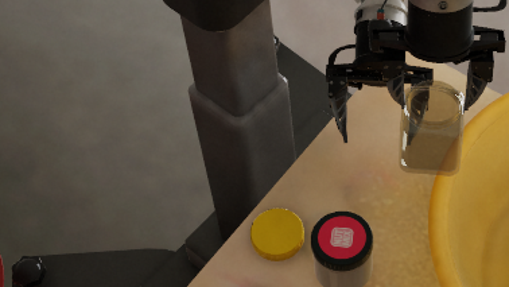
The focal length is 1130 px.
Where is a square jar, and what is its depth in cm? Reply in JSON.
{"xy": [420, 113], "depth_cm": 138.0}
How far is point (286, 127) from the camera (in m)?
1.849
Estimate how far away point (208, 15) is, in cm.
149.5
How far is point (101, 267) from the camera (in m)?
2.215
